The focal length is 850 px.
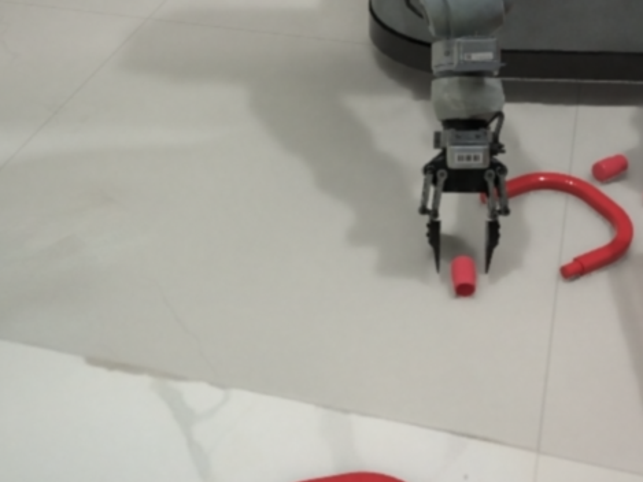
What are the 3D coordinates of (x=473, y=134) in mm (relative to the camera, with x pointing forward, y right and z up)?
(890, 160, 111)

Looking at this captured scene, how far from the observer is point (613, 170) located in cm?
109.0

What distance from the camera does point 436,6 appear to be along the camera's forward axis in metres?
0.913

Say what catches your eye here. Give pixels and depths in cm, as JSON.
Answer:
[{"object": "red foot cap", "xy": [462, 264], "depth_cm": 94.9}]

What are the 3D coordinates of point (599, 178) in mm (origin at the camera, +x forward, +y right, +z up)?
(1098, 360, 81)

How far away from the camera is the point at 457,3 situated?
0.898 m

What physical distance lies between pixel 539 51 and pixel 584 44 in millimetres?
62

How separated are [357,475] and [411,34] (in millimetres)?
698

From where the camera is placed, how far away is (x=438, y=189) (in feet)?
3.058

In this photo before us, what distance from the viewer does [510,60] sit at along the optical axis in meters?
1.205

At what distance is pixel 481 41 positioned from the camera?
853mm

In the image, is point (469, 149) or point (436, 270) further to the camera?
point (436, 270)

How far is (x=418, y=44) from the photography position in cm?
122.2

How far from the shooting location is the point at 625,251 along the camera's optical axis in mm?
987

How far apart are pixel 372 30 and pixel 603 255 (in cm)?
53.7
